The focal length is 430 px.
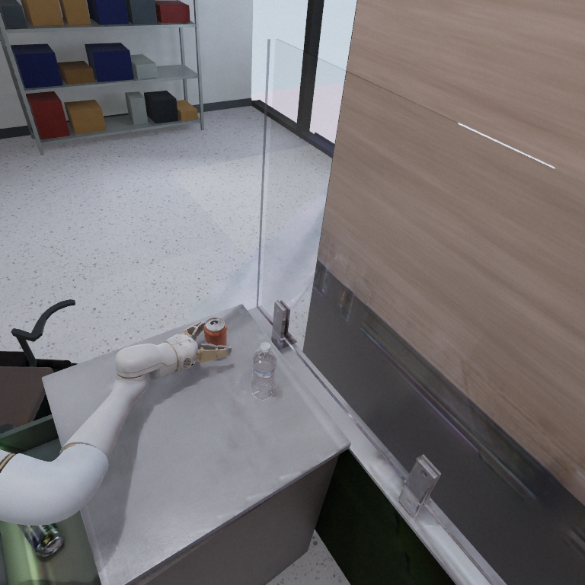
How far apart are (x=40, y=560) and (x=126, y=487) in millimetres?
336

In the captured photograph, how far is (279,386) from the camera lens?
47.86 inches

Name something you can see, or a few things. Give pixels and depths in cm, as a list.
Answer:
- clear plastic water bottle [264,363]: 107.1 cm

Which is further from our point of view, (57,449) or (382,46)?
(57,449)

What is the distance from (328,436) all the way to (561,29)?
1.01m

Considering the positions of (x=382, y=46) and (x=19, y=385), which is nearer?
(x=382, y=46)

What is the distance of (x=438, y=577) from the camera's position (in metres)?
1.08

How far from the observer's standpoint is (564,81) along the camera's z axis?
0.83m

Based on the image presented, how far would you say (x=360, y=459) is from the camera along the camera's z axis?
3.739 feet

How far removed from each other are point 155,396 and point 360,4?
1214 millimetres

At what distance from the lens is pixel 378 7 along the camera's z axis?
3.721 feet

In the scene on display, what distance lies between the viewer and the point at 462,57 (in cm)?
98.8

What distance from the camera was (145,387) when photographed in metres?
1.06

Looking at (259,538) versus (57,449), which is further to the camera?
(57,449)

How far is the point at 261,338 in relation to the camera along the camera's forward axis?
4.415ft

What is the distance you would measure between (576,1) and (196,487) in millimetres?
1245

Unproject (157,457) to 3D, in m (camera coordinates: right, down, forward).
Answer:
(-0.326, 0.398, 1.032)

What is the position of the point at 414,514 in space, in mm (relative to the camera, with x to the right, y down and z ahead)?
(292, 530, 1019)
